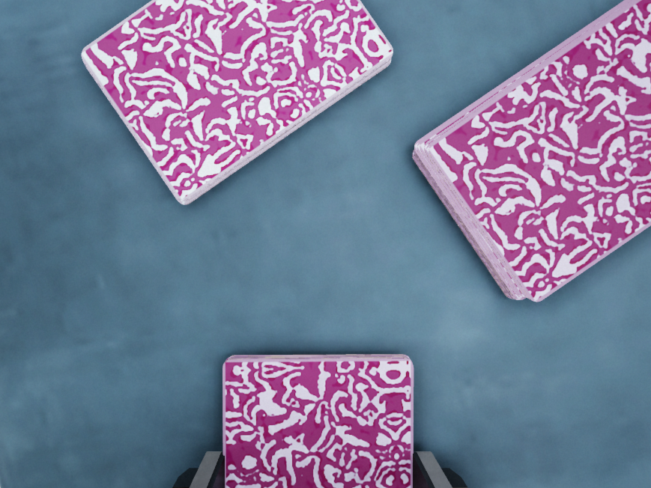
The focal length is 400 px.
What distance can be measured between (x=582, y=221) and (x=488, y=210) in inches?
1.22

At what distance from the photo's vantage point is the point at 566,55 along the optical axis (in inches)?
5.33

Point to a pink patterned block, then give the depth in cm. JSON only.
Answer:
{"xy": [273, 51], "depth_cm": 13.7}

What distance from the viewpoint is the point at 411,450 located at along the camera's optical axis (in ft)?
0.44

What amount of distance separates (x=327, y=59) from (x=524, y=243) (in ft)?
0.29

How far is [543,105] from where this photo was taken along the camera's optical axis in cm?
13.5

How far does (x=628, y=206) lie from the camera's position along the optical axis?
136mm

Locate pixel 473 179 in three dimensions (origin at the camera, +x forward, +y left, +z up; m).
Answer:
(0.134, -0.048, 0.021)

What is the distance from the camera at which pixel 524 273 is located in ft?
0.44

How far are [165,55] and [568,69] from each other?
5.28 inches

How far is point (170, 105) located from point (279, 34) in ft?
0.15

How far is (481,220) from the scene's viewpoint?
0.441 feet

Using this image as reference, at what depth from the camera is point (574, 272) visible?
0.14 meters

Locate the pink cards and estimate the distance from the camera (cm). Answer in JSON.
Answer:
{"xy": [446, 201], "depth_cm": 13.9}

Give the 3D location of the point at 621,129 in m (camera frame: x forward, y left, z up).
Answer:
(0.136, -0.096, 0.037)

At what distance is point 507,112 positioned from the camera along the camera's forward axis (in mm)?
135
